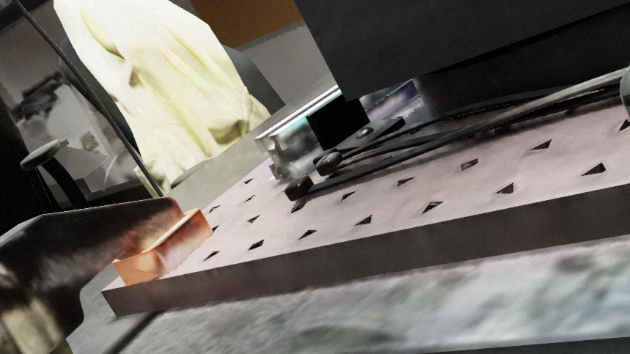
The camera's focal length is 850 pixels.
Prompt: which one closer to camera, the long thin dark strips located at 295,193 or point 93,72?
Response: The long thin dark strips located at 295,193

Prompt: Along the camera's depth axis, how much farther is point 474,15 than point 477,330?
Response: 9.3 centimetres

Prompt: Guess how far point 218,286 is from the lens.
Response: 29.4 centimetres

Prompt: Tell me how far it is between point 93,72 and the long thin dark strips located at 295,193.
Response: 121.3 centimetres

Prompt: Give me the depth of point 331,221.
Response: 27.2 centimetres

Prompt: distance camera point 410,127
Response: 30.6 centimetres

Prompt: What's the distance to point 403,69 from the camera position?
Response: 30.8 centimetres

